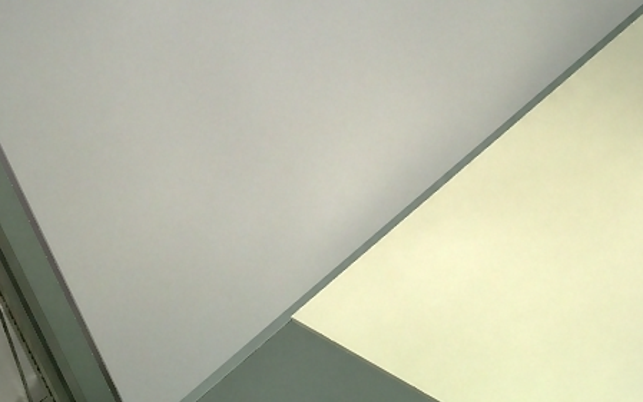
> How far apart, point to point, are the spot at pixel column 22, row 325 and the spot at pixel column 68, row 386, in m? Round it.
Somewhere around 0.1 m.
> Distance of the spot at pixel column 50, row 396 from the lens, in m? Round it.
Close to 3.3 m.
> how far the spot at pixel column 40, row 342 from the spot at pixel column 17, row 381
[m] Round it.
Somewhere around 0.2 m.
